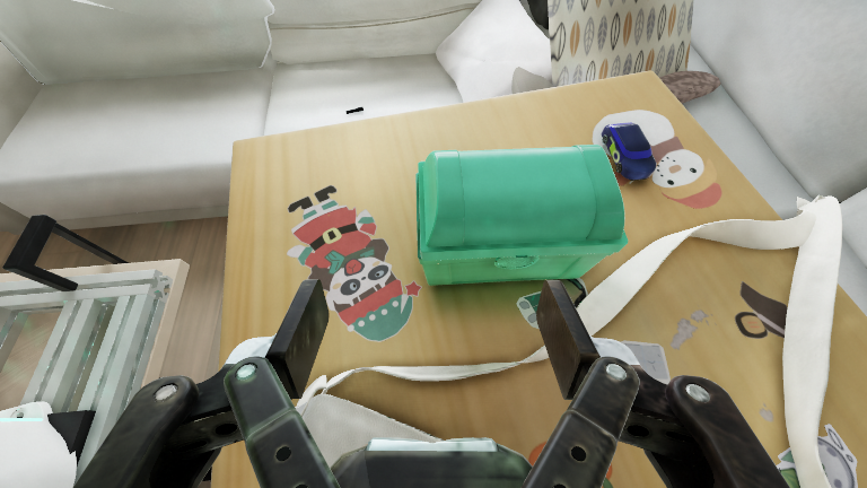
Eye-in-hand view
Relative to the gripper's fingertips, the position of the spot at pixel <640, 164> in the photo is higher.
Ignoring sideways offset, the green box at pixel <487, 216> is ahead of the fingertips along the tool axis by 7 centimetres.
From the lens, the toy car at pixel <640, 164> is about 33 centimetres away.
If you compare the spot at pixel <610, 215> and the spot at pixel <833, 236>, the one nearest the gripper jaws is the spot at pixel <610, 215>.
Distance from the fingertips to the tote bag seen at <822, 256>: 34 centimetres.
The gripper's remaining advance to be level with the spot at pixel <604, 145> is 24 centimetres.
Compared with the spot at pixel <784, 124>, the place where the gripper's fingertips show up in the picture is lower.
